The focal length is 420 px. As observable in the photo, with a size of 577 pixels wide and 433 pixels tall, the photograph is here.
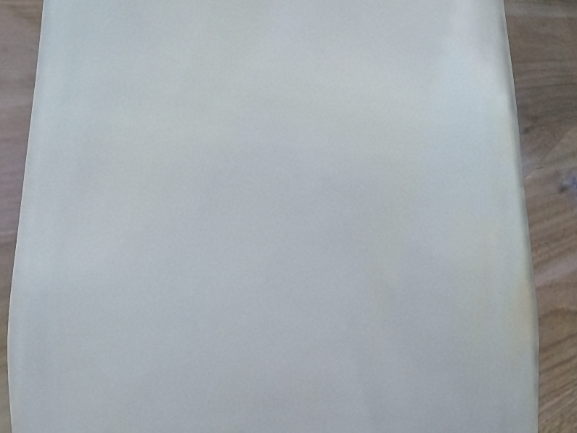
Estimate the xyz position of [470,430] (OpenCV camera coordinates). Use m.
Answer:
(0.029, 0.034, 0.067)

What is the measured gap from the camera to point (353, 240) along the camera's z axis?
0.07 m

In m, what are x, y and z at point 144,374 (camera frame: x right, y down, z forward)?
(-0.022, 0.025, 0.063)

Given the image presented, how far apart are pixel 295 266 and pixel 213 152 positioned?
0.02 m

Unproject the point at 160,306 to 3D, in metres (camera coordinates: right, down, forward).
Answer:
(-0.021, 0.014, 0.065)

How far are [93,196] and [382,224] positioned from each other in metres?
0.05

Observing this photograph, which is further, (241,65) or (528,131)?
(528,131)

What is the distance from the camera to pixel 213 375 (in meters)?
0.06

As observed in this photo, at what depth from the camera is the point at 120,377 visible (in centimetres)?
6.3

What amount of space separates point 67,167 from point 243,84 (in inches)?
1.29

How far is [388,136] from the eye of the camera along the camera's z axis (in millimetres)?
74

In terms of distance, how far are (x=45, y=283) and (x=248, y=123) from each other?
1.67 inches

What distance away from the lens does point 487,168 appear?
0.247 ft

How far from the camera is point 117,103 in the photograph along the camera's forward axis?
7.1cm

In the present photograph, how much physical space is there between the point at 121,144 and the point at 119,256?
1.9 cm

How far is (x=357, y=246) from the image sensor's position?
7.0 centimetres

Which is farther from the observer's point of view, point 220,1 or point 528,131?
point 528,131

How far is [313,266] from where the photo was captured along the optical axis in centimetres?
6.9

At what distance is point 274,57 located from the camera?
0.07 meters

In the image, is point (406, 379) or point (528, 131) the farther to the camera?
point (528, 131)

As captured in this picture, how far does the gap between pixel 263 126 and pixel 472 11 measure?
0.04 m
